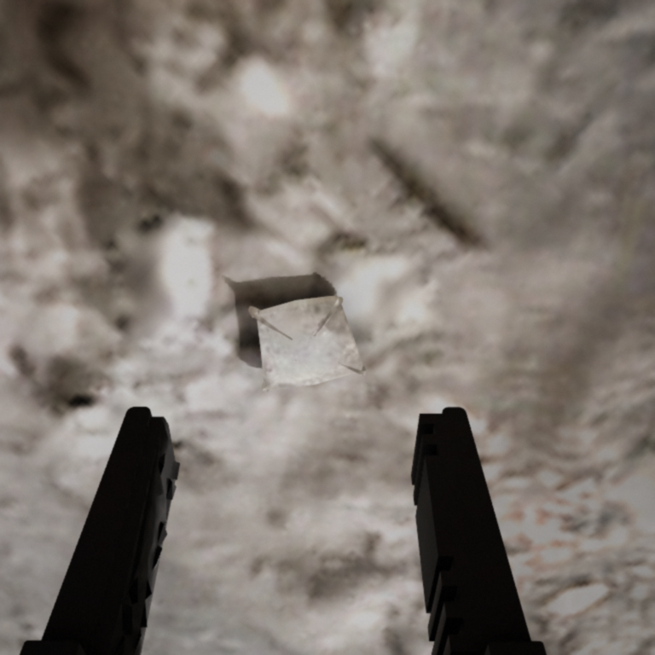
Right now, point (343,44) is 2.9 inches from the gripper tips.
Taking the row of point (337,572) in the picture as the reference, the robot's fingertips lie above it.
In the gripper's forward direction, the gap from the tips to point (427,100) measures 2.2 inches.
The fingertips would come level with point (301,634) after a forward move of 0.3 inches.
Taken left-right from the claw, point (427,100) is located 0.9 inches to the right.
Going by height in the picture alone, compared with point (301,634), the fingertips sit higher.
